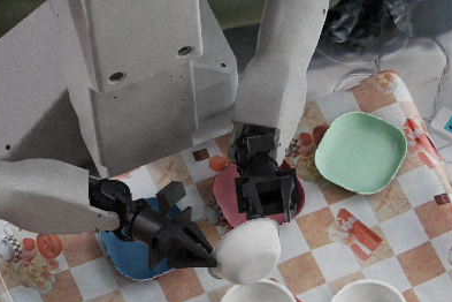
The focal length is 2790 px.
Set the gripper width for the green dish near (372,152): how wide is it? About 0.14 m across.
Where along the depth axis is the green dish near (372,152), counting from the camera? Its depth is about 4.78 m.
